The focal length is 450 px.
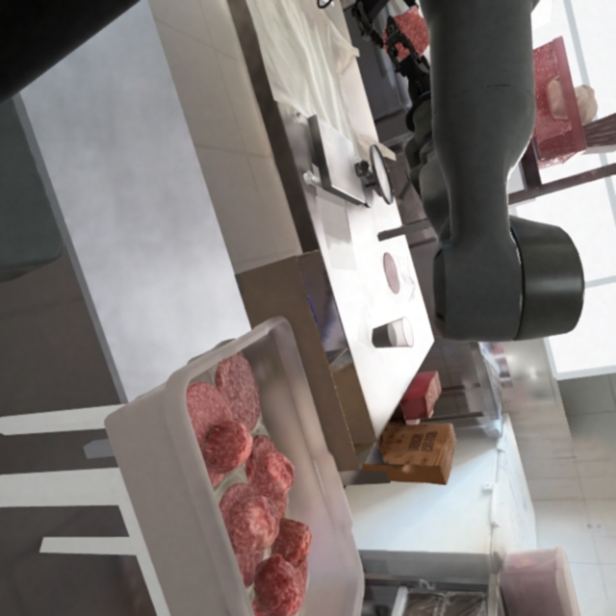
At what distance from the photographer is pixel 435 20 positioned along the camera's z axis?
1.350ft

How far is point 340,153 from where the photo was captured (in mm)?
1015

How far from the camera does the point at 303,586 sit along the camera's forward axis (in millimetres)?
809

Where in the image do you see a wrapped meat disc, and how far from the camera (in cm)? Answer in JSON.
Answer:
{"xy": [398, 271], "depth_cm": 126.6}

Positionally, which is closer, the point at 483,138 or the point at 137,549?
the point at 483,138

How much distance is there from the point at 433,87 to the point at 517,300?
0.213 meters

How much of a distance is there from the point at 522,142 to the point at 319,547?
778 millimetres

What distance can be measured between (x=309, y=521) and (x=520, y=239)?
0.692 meters

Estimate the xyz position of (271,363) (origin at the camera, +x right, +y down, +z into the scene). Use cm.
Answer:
(-6.6, 10.1, 82.0)

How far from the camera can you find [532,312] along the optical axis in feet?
1.136

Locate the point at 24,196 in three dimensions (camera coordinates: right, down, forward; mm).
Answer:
(-685, -269, 1091)

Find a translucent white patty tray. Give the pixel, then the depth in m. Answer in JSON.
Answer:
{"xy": [166, 513], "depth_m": 0.508}

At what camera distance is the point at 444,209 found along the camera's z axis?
19.19 inches

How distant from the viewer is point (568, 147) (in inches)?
37.89

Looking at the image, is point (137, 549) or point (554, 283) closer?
point (554, 283)

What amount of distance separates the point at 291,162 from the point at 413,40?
0.967 feet

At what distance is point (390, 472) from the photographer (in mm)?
920

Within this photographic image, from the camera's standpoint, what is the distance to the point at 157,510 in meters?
0.513

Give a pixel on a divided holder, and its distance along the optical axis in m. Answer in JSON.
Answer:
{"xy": [326, 384], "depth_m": 0.812}

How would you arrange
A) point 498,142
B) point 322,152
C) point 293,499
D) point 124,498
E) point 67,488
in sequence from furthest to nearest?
point 322,152, point 293,499, point 67,488, point 124,498, point 498,142

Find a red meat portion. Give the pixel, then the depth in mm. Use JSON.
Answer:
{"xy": [272, 576], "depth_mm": 625}
